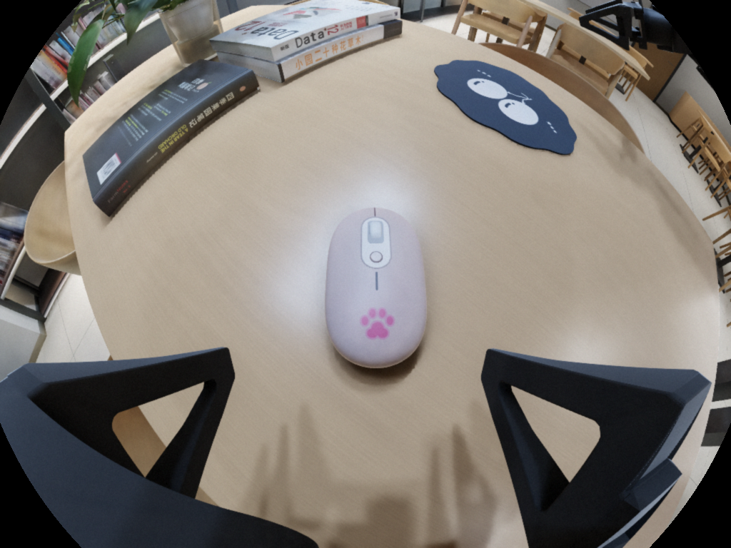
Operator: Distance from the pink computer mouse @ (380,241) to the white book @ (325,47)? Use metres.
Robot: Roughly 0.317 m.
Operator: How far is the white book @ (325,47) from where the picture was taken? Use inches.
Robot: I'd say 10.9 in.
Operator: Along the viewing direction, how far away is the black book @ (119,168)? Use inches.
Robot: I'd estimate 7.7 in.
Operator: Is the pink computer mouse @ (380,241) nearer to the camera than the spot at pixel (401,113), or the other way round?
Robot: Closer: the pink computer mouse @ (380,241)
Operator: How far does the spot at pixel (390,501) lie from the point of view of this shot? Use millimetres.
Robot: I'd estimate 128 mm.
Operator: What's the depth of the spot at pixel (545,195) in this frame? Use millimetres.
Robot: The depth is 214 mm.
